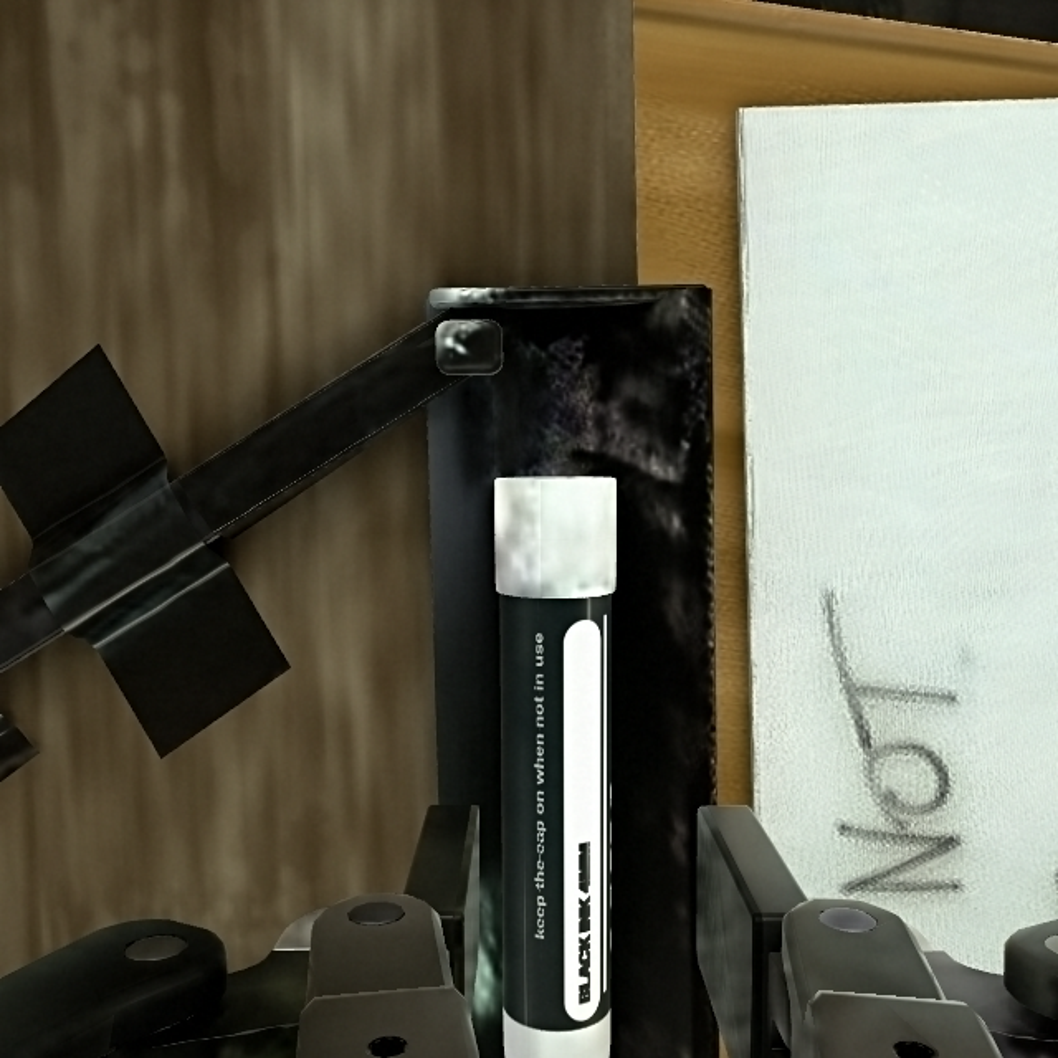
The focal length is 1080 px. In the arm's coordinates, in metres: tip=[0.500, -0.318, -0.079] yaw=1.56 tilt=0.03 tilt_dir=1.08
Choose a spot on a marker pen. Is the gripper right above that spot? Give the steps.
Marker pen: at (539, 625)
Where the gripper would land: (581, 848)
Offset right in the image ≈ -0.006 m
Offset up in the image ≈ 0.033 m
Image right, in the arm's axes = (cos(yaw), sin(yaw)) = (cos(1.56), sin(1.56)) = (0.011, 1.000)
Image up, in the arm's axes = (-sin(yaw), cos(yaw)) = (-1.000, 0.011)
Move = offset right × image right + offset up × image up = -0.006 × (0.011, 1.000) + 0.033 × (-1.000, 0.011) = (-0.033, -0.006) m
Target = tip + move = (0.500, -0.318) + (-0.033, -0.006) = (0.467, -0.324) m
Length of the move = √((-0.033)² + (-0.006)²) = 0.034 m
Lined up (within 0.02 m)? 0.034 ≥ 0.02, so no
